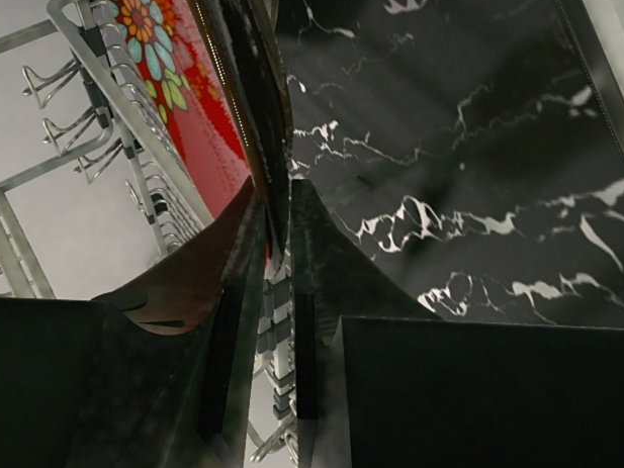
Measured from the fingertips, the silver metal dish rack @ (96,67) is 12.9 inches away.
